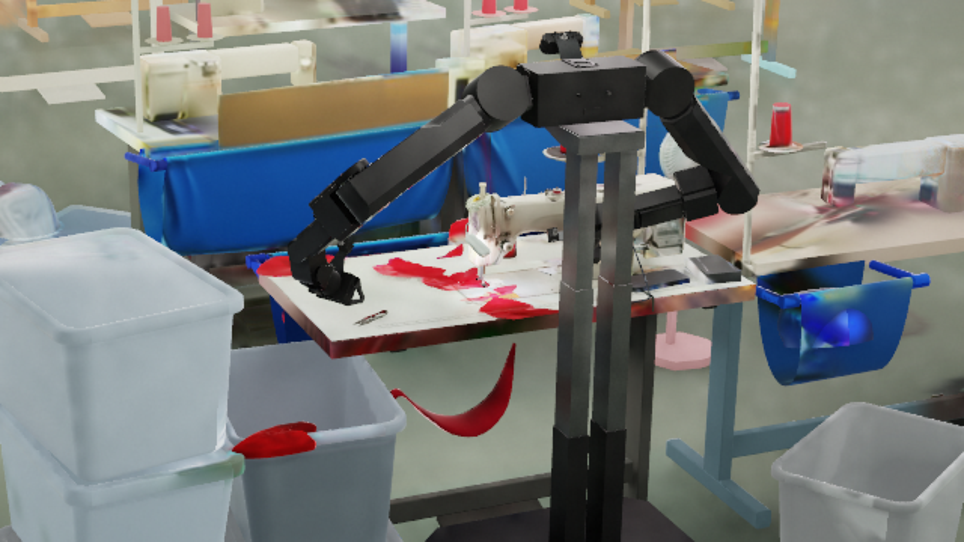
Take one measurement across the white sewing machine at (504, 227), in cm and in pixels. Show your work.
Actual size ≈ 26.9 cm
Edge pixels: (468, 255), (558, 187)
Apparent size = √((558 - 468)² + (255 - 187)²) = 113 px
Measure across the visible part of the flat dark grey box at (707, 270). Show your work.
Actual size ≈ 11.7 cm
Edge pixels: (688, 272), (736, 267)
Apparent size = √((736 - 688)² + (272 - 267)²) = 48 px
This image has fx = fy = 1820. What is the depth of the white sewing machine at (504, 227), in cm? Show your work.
Distance from the camera = focal length × actual size / apparent size = 1820 × 26.9 / 113 = 433.3 cm
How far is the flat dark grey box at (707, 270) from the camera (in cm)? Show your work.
Distance from the camera = focal length × actual size / apparent size = 1820 × 11.7 / 48 = 443.6 cm
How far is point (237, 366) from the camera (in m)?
4.30
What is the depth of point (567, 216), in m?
3.91
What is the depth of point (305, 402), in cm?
437.5
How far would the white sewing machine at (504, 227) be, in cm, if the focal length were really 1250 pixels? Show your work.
Distance from the camera = focal length × actual size / apparent size = 1250 × 26.9 / 113 = 297.6 cm
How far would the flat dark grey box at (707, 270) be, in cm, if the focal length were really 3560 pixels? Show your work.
Distance from the camera = focal length × actual size / apparent size = 3560 × 11.7 / 48 = 867.8 cm
